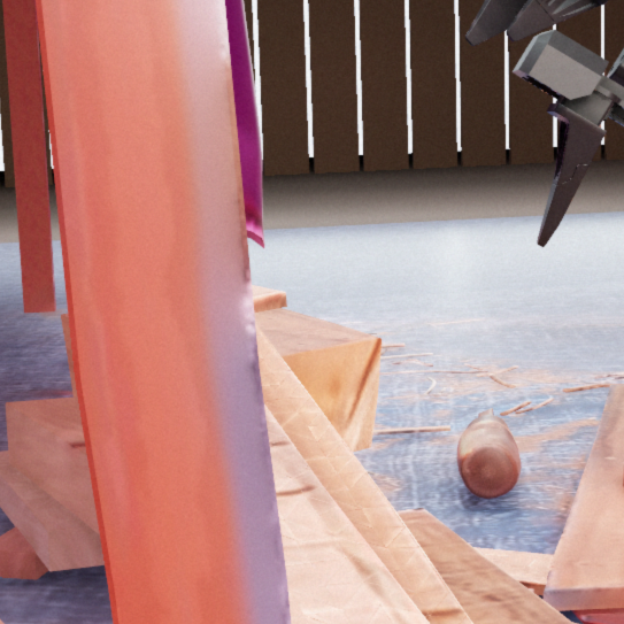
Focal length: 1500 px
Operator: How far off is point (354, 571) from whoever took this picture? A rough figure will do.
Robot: 46 centimeters, roughly.
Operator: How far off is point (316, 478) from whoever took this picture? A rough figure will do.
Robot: 52 centimeters, roughly.
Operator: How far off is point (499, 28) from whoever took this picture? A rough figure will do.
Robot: 132 centimeters, roughly.
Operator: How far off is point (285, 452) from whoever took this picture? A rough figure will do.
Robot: 53 centimeters, roughly.
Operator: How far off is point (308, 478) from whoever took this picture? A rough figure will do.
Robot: 52 centimeters, roughly.
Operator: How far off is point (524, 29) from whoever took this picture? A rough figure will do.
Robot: 122 centimeters, roughly.
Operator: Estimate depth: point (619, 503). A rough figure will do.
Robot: Approximately 76 centimeters.
